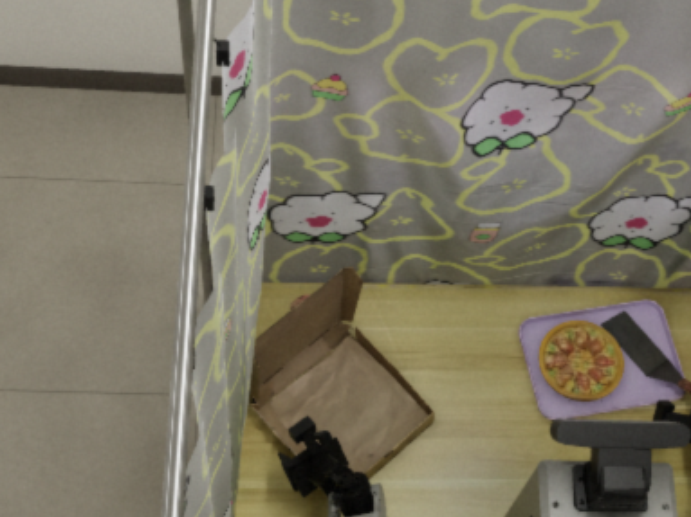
> Between the purple tray at pixel x=643, y=312 and pixel x=98, y=429, which is further from where the shot was taken?
pixel x=98, y=429
> Can you tell how far the brown cardboard pizza box at pixel x=285, y=339 is from the camera?
2.34 m
> Depth of the round pizza at pixel x=574, y=364 from the viewer?
2.50 m
> Say the depth of pixel x=587, y=308.
2.56 m
> How do pixel x=370, y=380 and pixel x=36, y=125 compare, which is closer to the camera?
pixel x=370, y=380
